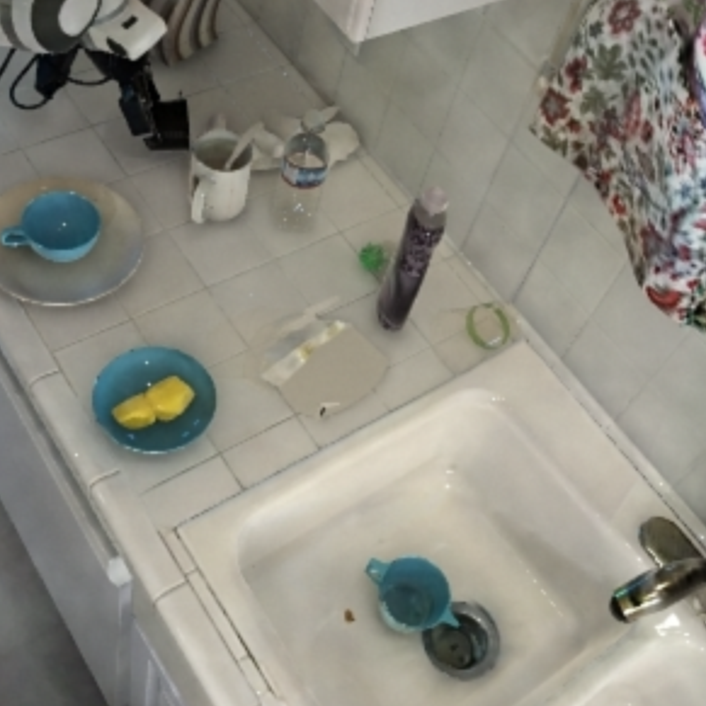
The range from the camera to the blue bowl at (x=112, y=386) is 117 cm.
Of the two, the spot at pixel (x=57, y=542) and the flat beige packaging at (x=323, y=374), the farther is the spot at pixel (x=57, y=542).
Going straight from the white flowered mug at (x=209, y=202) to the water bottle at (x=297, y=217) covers 12 cm.
